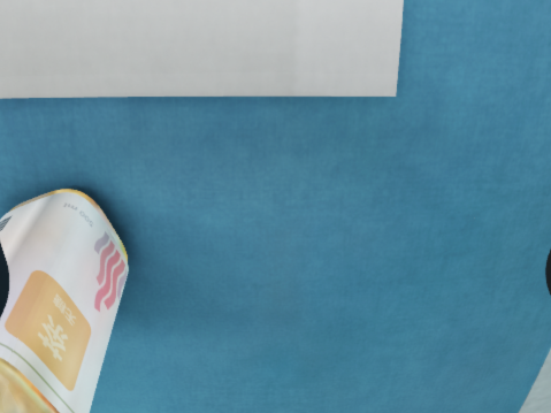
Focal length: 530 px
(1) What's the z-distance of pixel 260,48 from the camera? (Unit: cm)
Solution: The range from the camera to pixel 260,48 is 22.9 cm.
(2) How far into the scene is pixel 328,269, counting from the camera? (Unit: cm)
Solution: The z-distance from the camera to pixel 328,269 is 29.7 cm.
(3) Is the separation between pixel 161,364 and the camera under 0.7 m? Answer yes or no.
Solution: Yes.
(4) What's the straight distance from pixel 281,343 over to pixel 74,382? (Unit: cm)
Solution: From pixel 281,343 to pixel 74,382 it is 16.1 cm.
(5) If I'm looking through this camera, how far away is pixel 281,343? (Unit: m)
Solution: The camera is separated from pixel 281,343 by 0.326 m.
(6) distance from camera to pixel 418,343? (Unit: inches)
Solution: Pixel 418,343 has a depth from the camera of 13.2 in.
